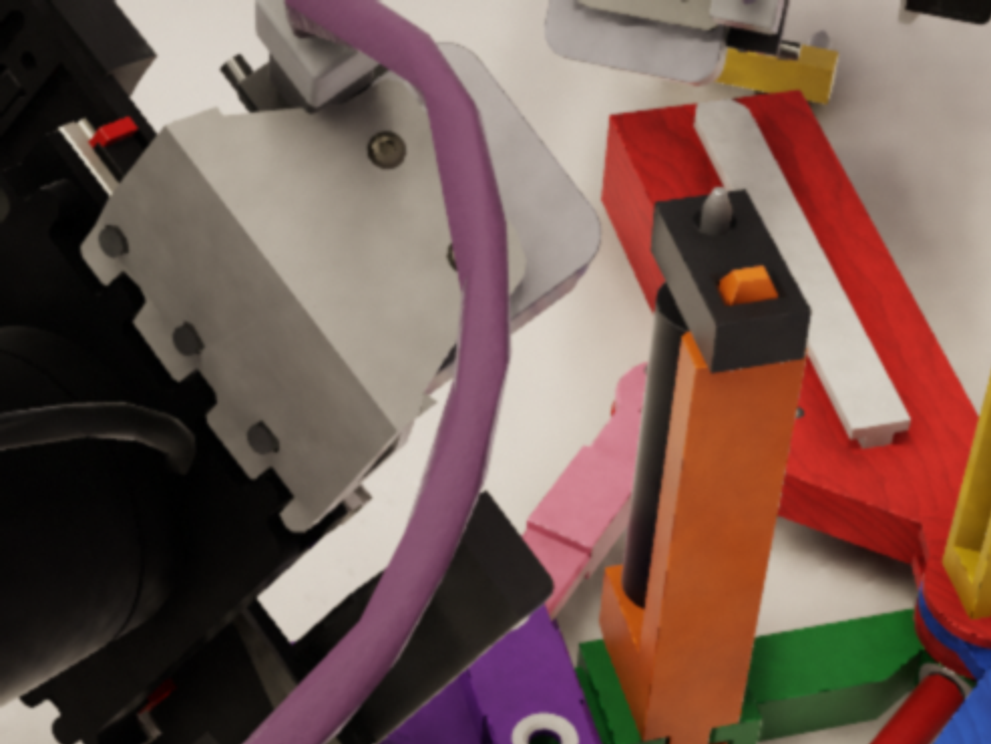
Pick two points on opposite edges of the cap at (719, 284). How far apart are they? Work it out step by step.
True size ≈ 2.4 cm
Endpoints: (677, 306), (781, 254)
Apparent size = √((781 − 677)² + (306 − 254)²) = 116 px
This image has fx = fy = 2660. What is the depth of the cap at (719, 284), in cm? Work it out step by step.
Distance from the camera = focal length × true size / apparent size = 2660 × 2.4 / 116 = 55.0 cm
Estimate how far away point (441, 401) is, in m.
0.71
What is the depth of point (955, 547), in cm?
63.6
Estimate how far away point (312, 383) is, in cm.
40.5
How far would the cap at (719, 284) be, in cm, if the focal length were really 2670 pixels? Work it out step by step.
Distance from the camera = focal length × true size / apparent size = 2670 × 2.4 / 116 = 55.2 cm
